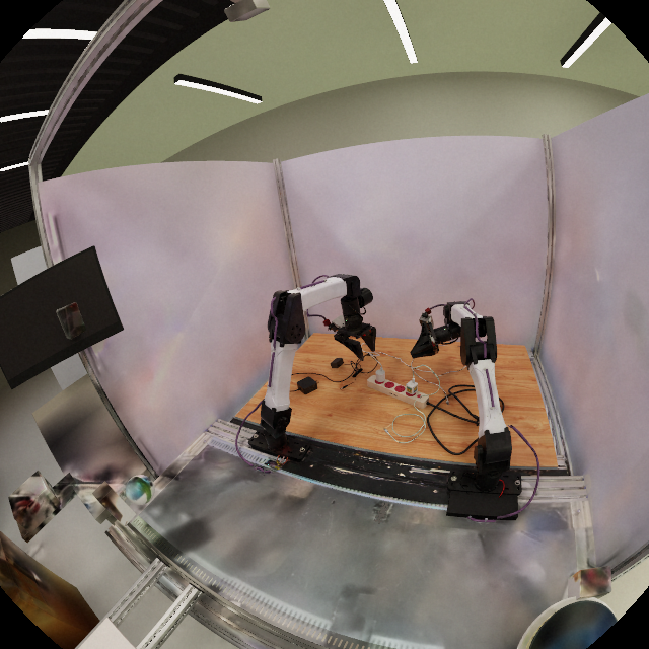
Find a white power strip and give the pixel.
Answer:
(382, 387)

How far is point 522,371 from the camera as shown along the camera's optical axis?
95.9 cm

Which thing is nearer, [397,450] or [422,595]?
[422,595]

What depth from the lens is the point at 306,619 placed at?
35.6 cm

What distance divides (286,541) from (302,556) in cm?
5.9

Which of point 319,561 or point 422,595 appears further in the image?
point 319,561

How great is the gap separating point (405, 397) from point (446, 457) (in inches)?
11.15

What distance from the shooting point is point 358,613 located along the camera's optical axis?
1.182ft

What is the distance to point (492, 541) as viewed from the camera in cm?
43.8

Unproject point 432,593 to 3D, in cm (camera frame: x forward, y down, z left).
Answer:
(36.8, 54.3, -21.8)

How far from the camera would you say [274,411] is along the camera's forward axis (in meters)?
0.75

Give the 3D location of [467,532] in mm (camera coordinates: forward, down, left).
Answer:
(478, 477, -328)

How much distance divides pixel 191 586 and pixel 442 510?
2.020ft

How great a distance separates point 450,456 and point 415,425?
0.555 ft

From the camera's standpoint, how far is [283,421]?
2.531 ft

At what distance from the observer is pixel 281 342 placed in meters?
0.72

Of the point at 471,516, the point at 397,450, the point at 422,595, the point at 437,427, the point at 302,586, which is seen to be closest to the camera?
the point at 422,595

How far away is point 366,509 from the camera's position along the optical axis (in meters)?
0.60
